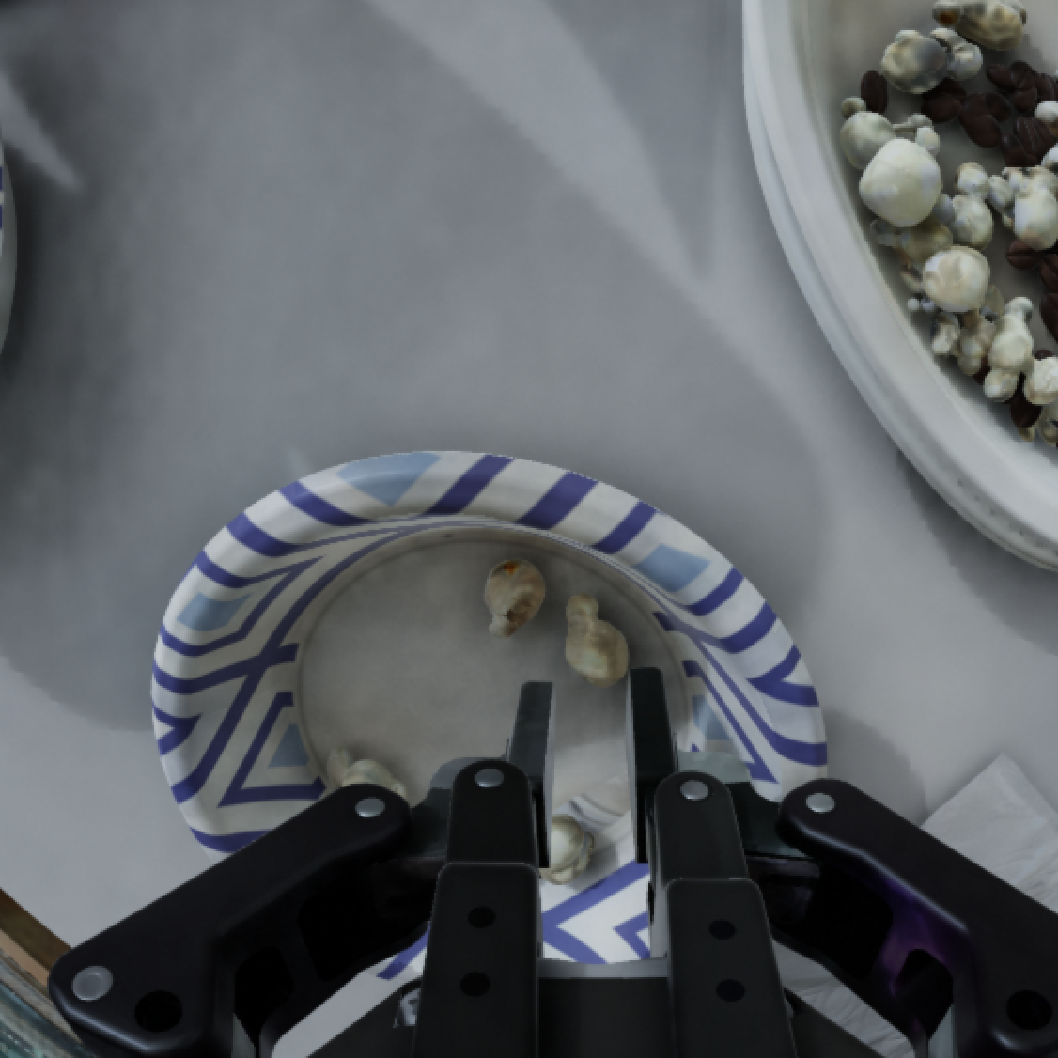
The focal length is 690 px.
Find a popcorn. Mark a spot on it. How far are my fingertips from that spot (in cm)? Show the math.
Where the fingertips would meet: pixel (592, 711), depth ~ 14.4 cm
Popcorn: pixel (583, 643), depth ~ 14.7 cm
Ahead = object depth - fingertip depth = 14.7 - 14.4 = 0.3 cm
Right of the fingertips ~ -0.2 cm
Down from the fingertips ~ -1.4 cm
Straight-line distance = sqrt(ahead**2 + right**2 + down**2) = sqrt(0.3**2 + (-0.2)**2 + (-1.4)**2) = 1.4 cm
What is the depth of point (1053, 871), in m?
0.192
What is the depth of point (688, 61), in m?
0.122
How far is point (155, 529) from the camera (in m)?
0.154
